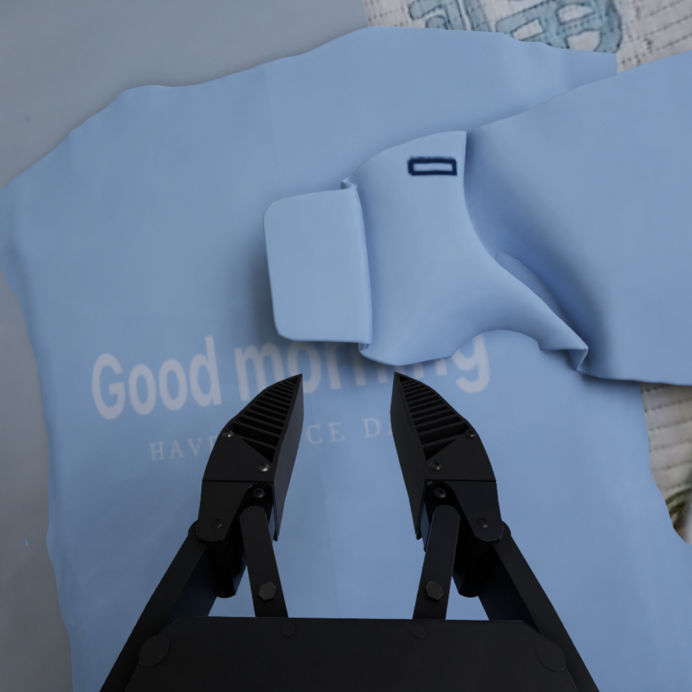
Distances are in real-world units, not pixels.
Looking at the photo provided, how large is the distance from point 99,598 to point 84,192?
0.307 meters

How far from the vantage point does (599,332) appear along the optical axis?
23.0 centimetres

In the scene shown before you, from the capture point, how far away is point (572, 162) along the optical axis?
0.741 feet

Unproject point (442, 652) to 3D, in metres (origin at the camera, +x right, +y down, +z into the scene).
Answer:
(0.017, 0.055, 0.070)

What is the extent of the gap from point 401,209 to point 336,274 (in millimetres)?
54

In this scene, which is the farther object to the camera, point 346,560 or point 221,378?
point 221,378

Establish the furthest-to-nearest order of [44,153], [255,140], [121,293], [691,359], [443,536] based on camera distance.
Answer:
1. [44,153]
2. [121,293]
3. [255,140]
4. [691,359]
5. [443,536]

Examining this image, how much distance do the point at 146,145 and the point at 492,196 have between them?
0.252 meters

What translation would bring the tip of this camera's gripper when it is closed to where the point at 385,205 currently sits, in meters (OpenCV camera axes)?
(0.022, -0.105, 0.046)

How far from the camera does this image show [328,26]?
0.900 ft

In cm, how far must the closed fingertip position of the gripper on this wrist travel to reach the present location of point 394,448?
8.9

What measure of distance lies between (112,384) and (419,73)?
0.310 m

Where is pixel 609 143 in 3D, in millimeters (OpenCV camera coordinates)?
(151, -116, 224)

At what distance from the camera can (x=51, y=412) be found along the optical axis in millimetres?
304

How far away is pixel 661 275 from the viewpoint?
22.2 cm

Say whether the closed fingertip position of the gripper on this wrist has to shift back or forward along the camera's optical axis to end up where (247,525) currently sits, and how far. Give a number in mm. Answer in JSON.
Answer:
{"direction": "back", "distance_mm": 75}

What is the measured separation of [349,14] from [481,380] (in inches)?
10.58

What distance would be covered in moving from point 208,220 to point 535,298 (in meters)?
0.226

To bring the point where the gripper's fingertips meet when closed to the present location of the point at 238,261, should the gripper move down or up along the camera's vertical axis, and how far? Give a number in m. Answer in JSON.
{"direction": "up", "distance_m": 0.082}

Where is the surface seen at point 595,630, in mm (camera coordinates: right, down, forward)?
(150, 172, 234)

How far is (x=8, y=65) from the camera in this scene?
326 mm

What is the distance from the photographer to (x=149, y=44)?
301 millimetres

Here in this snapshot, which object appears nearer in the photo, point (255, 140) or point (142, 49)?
point (255, 140)

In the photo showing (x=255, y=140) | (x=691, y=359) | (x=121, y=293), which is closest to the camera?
(x=691, y=359)

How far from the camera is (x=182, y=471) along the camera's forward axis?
27.8cm

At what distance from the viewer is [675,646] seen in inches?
9.23

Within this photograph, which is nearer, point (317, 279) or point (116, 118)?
point (317, 279)
